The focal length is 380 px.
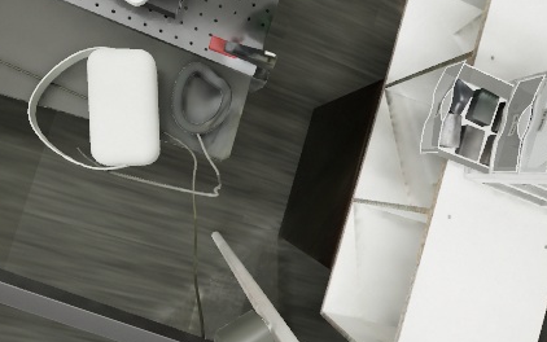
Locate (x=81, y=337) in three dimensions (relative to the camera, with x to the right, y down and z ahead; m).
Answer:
(-0.693, 0.597, 1.297)

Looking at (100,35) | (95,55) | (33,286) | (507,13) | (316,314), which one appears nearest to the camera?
(33,286)

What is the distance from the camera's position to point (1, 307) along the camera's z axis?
48.35 inches

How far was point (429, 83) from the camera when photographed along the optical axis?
89.6cm

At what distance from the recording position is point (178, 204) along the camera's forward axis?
54.65 inches

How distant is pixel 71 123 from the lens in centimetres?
128.8

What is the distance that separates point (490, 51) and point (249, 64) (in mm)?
441

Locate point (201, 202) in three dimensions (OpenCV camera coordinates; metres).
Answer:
(-0.276, 0.122, 1.412)

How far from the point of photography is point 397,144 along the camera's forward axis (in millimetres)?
1016

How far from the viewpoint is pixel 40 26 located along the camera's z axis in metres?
0.570

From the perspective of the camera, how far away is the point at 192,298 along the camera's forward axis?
140.4 centimetres

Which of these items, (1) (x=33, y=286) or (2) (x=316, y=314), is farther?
(2) (x=316, y=314)

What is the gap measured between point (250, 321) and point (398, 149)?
2.804 feet

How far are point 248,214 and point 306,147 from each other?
1.130 ft

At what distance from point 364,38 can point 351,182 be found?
80.5 centimetres

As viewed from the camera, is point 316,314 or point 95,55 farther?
point 316,314

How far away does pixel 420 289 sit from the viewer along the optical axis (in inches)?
27.01

